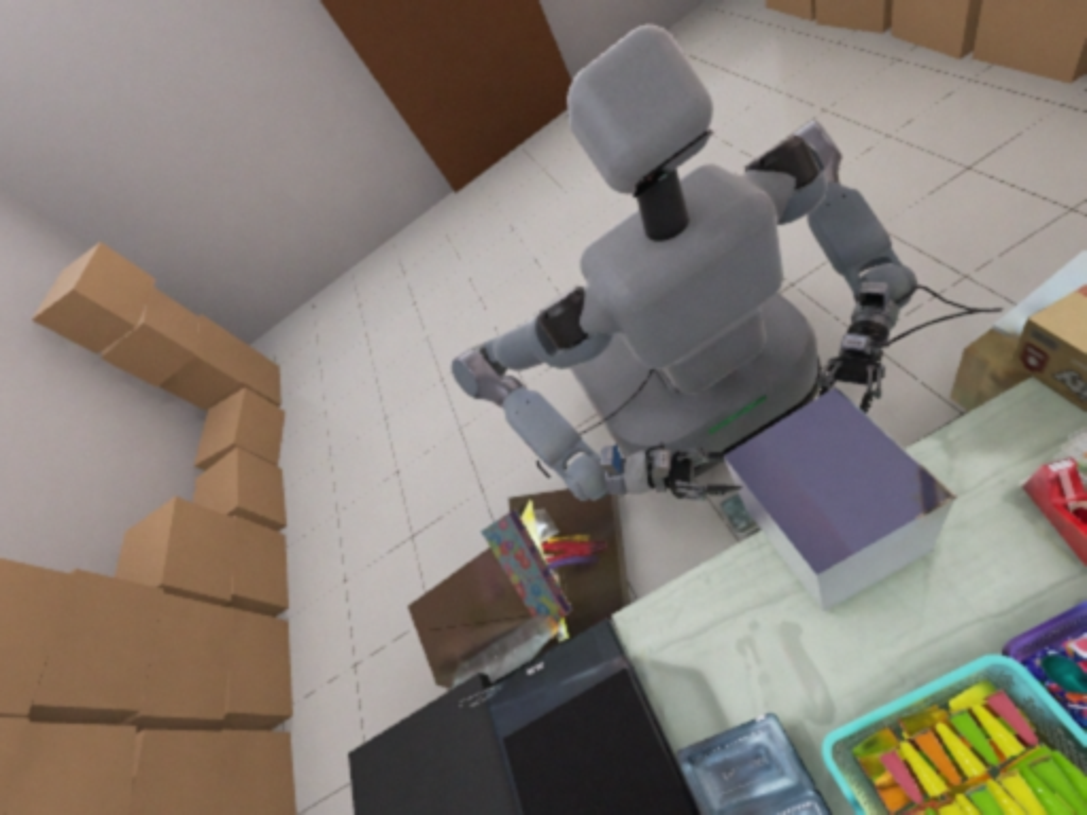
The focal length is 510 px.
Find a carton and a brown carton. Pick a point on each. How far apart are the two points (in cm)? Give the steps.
Carton: pixel (818, 506), depth ≈ 79.9 cm
Brown carton: pixel (487, 595), depth ≈ 132.7 cm
Offset in the image plane ≈ 66.3 cm
Depth offset = 132.7 - 79.9 = 52.8 cm
Total distance = √(offset in the image plane² + depth offset²) = √(66.3² + 52.8²) = 84.8 cm
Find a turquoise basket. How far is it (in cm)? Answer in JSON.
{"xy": [888, 714], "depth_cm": 78.4}
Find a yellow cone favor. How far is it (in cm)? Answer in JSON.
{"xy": [930, 777], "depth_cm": 73.7}
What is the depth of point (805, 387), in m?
1.285
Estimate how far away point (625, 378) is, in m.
1.385
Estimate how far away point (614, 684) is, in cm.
99.9
